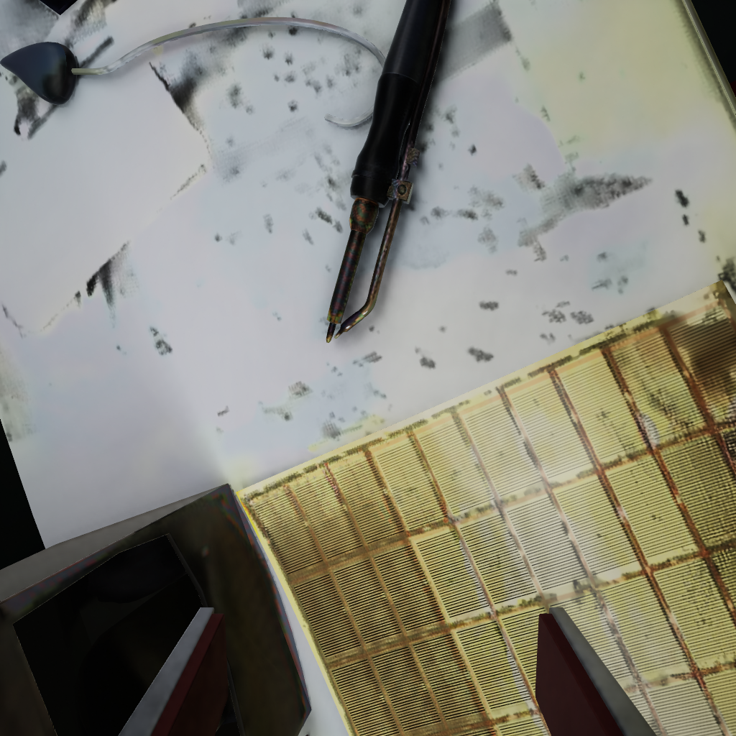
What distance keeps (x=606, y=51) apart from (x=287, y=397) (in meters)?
0.219

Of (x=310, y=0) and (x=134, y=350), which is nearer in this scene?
(x=310, y=0)

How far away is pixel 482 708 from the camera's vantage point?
0.827 ft

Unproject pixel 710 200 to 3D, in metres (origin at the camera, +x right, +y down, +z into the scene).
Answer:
(0.144, -0.070, 0.212)

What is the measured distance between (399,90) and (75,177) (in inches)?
8.01

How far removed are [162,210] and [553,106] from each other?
0.688 ft

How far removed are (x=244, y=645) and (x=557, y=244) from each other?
241 millimetres

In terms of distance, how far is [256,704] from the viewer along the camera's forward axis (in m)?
0.238

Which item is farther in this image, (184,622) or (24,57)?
(24,57)

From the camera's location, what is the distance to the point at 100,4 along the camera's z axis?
28.8cm

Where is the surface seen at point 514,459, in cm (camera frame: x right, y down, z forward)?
(7.0, 4.3, 23.9)

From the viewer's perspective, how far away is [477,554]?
0.810 ft

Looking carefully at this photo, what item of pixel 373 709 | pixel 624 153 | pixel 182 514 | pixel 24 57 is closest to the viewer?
pixel 624 153

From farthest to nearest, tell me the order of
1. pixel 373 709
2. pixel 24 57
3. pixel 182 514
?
pixel 24 57, pixel 373 709, pixel 182 514

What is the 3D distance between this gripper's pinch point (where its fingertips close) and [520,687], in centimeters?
16.2

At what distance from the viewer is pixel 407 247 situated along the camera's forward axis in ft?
0.815

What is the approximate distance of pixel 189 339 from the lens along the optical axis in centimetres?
28.6

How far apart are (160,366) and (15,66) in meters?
0.193

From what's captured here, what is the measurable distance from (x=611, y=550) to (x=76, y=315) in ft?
1.050

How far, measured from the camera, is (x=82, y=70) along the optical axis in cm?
28.7

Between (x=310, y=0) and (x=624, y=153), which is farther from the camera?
(x=310, y=0)

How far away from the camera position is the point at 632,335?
8.73 inches

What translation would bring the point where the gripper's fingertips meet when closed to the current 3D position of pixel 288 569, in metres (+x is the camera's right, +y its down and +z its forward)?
(-0.047, 0.037, 0.147)

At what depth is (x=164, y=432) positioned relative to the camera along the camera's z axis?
0.295 m

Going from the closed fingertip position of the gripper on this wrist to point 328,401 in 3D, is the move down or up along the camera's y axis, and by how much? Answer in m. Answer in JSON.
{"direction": "up", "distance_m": 0.054}

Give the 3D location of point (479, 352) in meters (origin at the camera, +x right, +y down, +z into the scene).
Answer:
(0.054, -0.007, 0.242)

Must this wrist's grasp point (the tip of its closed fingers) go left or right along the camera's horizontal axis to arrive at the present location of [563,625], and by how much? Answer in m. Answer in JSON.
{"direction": "right", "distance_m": 0.042}
